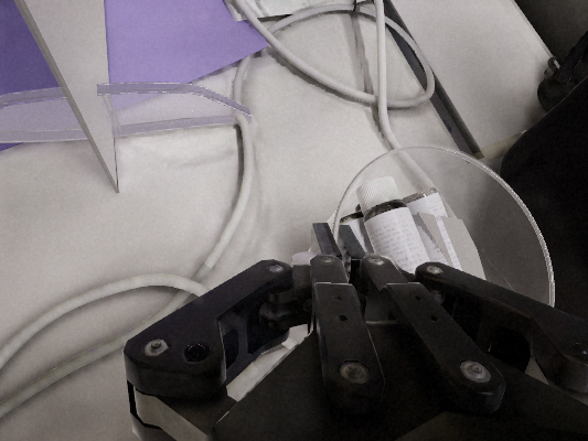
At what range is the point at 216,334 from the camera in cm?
8.8

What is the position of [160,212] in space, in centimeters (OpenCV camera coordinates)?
(-10.1, -0.6, 27.2)

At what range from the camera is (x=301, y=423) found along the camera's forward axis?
0.07 meters

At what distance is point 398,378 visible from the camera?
8.2 centimetres

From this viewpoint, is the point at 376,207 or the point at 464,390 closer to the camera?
the point at 464,390

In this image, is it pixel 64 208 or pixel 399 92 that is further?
pixel 399 92

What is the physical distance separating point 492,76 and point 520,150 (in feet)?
0.36

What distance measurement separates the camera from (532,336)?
10.1cm

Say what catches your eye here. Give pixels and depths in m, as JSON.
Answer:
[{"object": "divider screen", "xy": [64, 33], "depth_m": 0.170}, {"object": "flat grey scrap", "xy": [470, 255], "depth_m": 0.203}, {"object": "cable", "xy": [70, 368], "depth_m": 0.225}]

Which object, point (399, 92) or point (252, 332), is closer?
point (252, 332)

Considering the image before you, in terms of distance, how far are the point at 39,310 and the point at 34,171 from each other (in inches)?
4.00

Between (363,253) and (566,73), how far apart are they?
0.36m

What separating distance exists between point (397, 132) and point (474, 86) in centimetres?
10.6

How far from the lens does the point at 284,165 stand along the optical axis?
30.2 centimetres

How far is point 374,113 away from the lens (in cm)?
33.4

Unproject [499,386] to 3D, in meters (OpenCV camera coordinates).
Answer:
(0.040, 0.033, 0.072)

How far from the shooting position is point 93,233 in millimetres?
259

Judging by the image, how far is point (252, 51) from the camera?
1.037 ft
